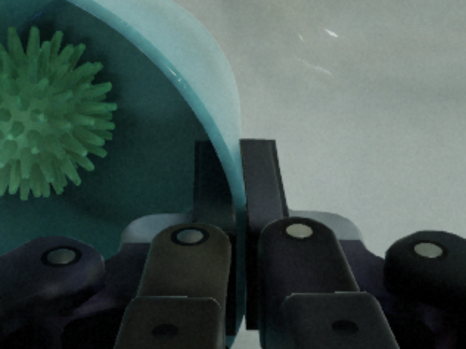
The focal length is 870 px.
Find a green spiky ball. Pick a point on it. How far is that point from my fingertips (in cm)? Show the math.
Where the fingertips would meet: at (237, 185), depth ≈ 17.8 cm
Green spiky ball: at (39, 118), depth ≈ 18.4 cm
Ahead = object depth - fingertip depth = 18.4 - 17.8 = 0.6 cm
Right of the fingertips ≈ -4.2 cm
Down from the fingertips ≈ -1.3 cm
Total distance = √(ahead² + right² + down²) = √(0.6² + (-4.2)² + (-1.3)²) = 4.4 cm
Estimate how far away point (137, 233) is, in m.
0.143
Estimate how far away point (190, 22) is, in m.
0.196
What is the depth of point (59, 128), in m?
0.194
